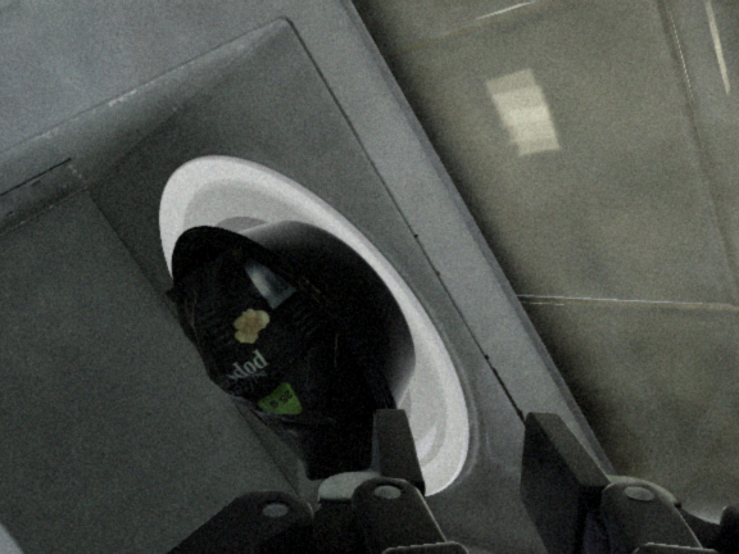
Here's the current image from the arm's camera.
**Question:** Give an estimate of the distance between the spot at pixel (169,530) and the spot at pixel (264,310). Use cm.
**Answer:** The distance of the spot at pixel (169,530) from the spot at pixel (264,310) is about 32.4cm.

**Question:** Tell me how far it is between the spot at pixel (347,195) and the spot at pixel (338,503). Use cm.
**Answer:** Straight-line distance, the spot at pixel (347,195) to the spot at pixel (338,503): 26.8cm.

**Question:** Where along the depth axis is the spot at pixel (95,110), counting from the camera in cm?
**Answer:** The depth of the spot at pixel (95,110) is 28.3cm.

